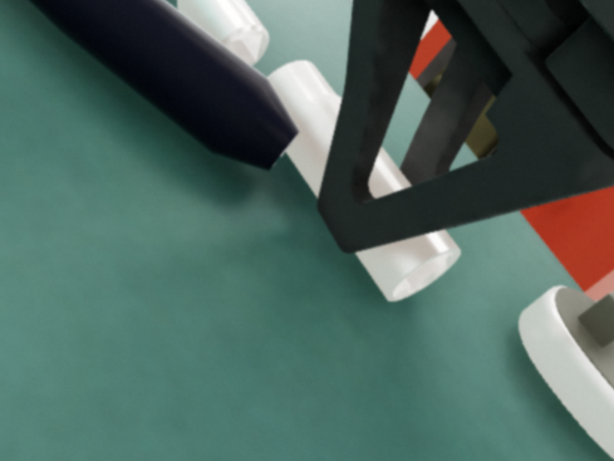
(1) How much distance separates the camera from the surface at x=317, y=133?
1: 35cm
2: 122cm
3: 65cm
4: 19cm
Solution: 4
(2) Camera distance of the surface at x=74, y=37?
1: 29cm
2: 17cm
3: 6cm
4: 10cm
Solution: 2
(3) is the surface at x=378, y=11 nearer to camera compared to the surface at x=554, y=137
1: Yes
2: No
Solution: 2
(4) Could you estimate how far the surface at x=465, y=211 is from the camera?
1: 7cm
2: 14cm
3: 30cm
Solution: 2
(5) What's the length of the vector from the surface at x=554, y=137 to the surface at x=378, y=11?
1: 4cm
2: 3cm
Solution: 1
(6) What's the range from the camera to the surface at x=604, y=249?
1: 656cm
2: 143cm
3: 306cm
4: 67cm
Solution: 2
(7) How far away does the surface at x=604, y=398 sit from the point where this was shot?
1: 56cm
2: 32cm
3: 18cm
Solution: 3
